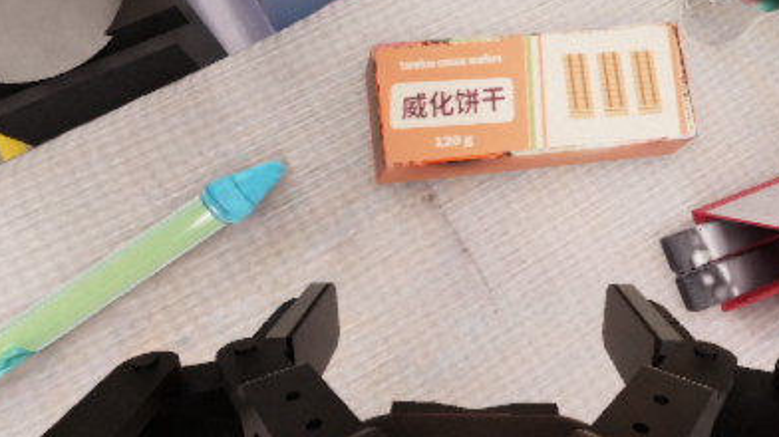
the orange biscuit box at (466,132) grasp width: 0.094 meters
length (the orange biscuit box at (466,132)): 0.230 meters
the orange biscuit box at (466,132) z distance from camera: 0.307 meters
